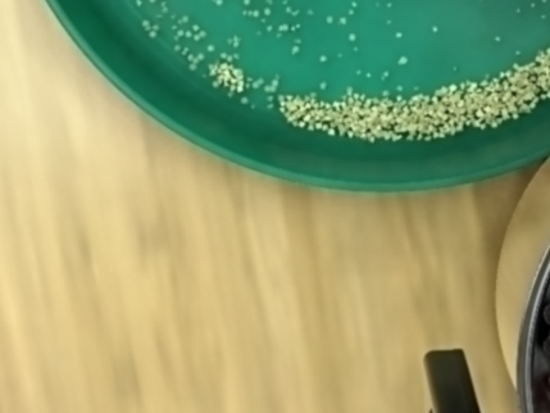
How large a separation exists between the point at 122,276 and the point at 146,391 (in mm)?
33

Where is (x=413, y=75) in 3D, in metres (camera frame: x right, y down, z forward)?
(0.036, -0.034, 0.221)

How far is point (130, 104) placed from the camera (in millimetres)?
233

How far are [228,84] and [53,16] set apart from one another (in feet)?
0.163

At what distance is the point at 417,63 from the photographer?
221 millimetres

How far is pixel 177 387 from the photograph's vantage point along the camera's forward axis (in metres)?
0.248

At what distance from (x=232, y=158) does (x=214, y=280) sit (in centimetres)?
4.5

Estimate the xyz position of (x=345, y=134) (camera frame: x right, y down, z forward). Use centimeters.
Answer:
(1.8, -1.9, 22.6)

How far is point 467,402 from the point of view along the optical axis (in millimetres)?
136

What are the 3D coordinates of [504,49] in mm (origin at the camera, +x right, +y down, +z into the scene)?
(59, -40, 218)

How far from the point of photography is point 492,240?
23.1cm

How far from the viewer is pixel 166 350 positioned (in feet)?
0.807

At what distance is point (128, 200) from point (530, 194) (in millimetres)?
106

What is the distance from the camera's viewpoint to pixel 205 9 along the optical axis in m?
0.223

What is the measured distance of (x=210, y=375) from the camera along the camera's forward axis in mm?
246

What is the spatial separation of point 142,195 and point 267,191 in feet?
0.110

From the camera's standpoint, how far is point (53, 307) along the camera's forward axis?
247mm
